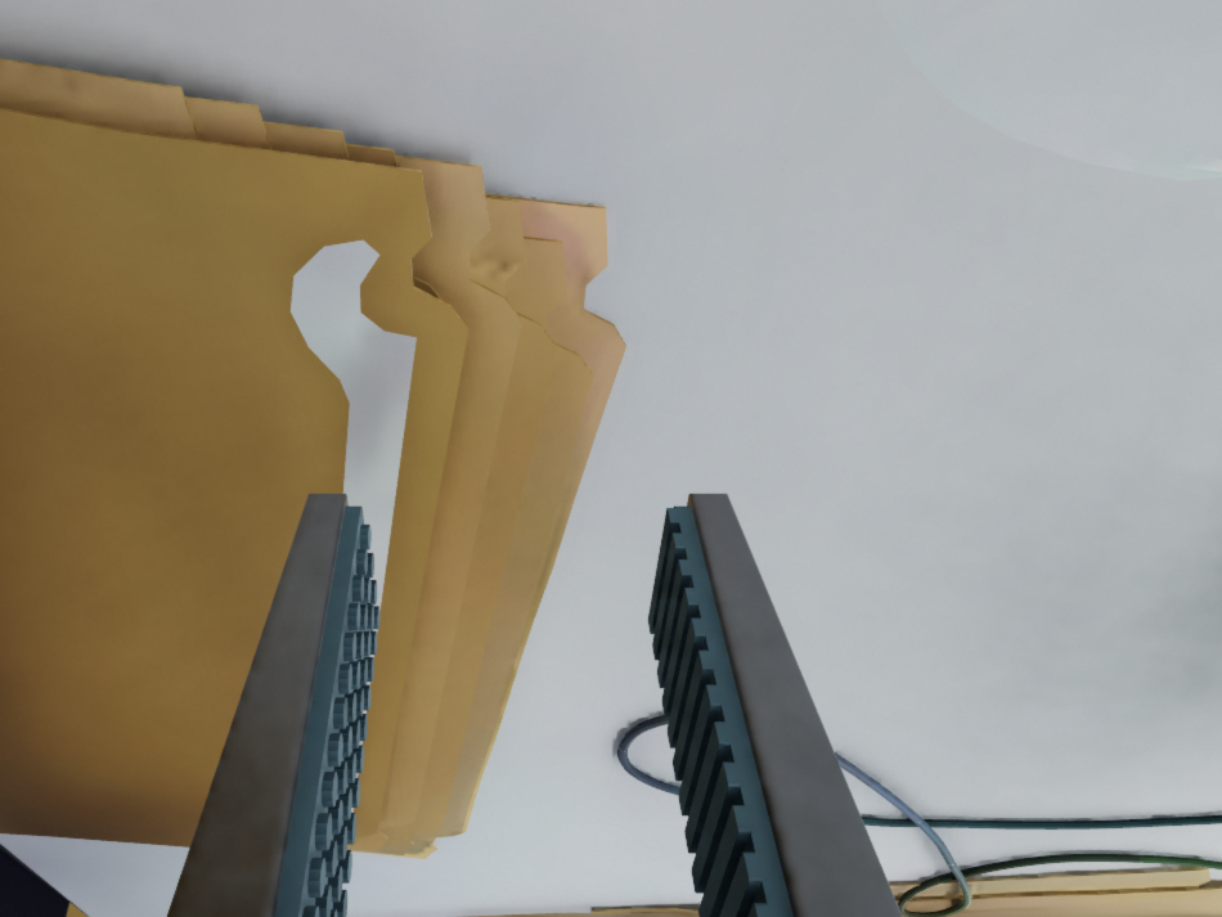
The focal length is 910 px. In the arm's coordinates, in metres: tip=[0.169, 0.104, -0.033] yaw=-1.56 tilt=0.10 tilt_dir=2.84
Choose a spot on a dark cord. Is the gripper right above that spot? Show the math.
Dark cord: at (1011, 825)
Where the gripper would land: (519, 275)
Gap right in the image ≈ 0.180 m
Gap up in the image ≈ -0.232 m
Image right, in the arm's axes = (cos(yaw), sin(yaw)) = (cos(-1.56), sin(-1.56)) = (0.011, -1.000)
Image up, in the arm's axes = (-sin(yaw), cos(yaw)) = (1.000, 0.011)
Move = gap right * image right + gap up * image up = 0.180 * (0.011, -1.000) + (-0.232) * (1.000, 0.011) = (-0.230, -0.183) m
Target = tip + move = (0.169, 0.104) + (-0.230, -0.183) = (-0.061, -0.079) m
Length of the move = sqrt((-0.230)^2 + (-0.183)^2) = 0.294 m
Lined up (within 0.02 m)? 0.294 >= 0.02, so no
